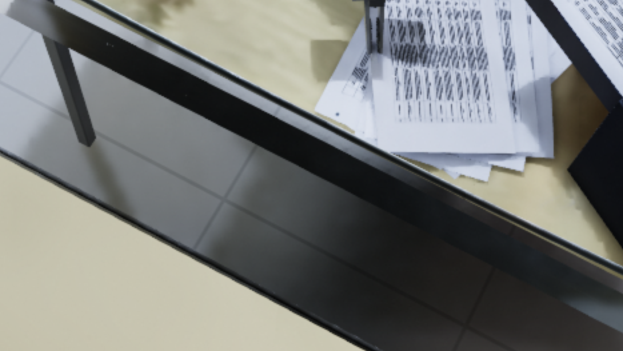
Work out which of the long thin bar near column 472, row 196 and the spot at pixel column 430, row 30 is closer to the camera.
long thin bar near column 472, row 196
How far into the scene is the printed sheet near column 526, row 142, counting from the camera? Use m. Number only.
1.69
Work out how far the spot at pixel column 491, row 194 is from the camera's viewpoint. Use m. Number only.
1.67
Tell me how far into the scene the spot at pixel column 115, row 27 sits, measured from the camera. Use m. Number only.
2.60
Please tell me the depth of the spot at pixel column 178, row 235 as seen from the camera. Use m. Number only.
2.42
